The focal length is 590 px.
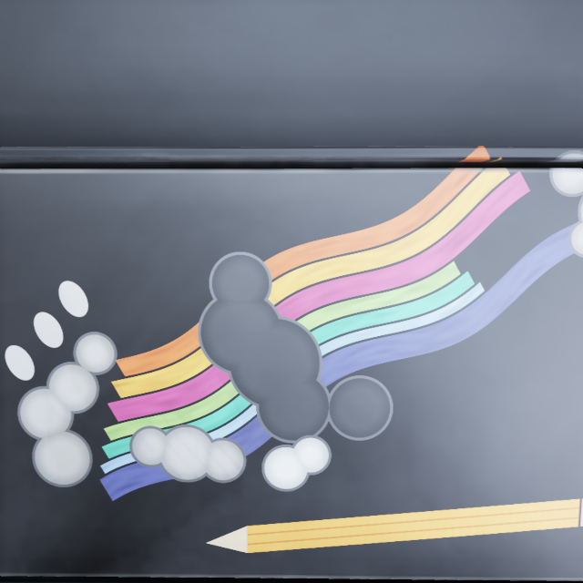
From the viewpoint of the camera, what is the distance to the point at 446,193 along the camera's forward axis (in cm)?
11.9

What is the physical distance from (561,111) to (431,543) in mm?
109

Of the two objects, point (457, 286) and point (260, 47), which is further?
point (260, 47)

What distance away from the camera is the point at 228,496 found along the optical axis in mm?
127

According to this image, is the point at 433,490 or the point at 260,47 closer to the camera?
the point at 433,490

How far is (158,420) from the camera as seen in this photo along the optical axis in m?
0.125

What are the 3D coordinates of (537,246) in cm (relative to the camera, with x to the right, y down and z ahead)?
(5.0, -0.9, 12.0)

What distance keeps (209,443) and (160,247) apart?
0.043m

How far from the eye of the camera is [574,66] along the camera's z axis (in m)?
0.148

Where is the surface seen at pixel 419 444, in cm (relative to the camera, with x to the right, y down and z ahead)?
(2.7, 3.2, 12.5)

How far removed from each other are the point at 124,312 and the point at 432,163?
7.2 cm

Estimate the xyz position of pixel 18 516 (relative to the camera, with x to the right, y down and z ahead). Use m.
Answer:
(-0.059, 0.049, 0.128)

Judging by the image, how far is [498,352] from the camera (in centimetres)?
12.2

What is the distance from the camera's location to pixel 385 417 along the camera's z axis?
0.124 meters

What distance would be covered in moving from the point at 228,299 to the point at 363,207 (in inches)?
1.32

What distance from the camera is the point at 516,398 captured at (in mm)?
124

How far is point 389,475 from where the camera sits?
0.126 m

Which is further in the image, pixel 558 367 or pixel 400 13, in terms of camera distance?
pixel 400 13

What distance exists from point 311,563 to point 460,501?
0.114 feet

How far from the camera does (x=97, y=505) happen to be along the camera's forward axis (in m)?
0.128

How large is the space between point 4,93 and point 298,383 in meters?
0.106
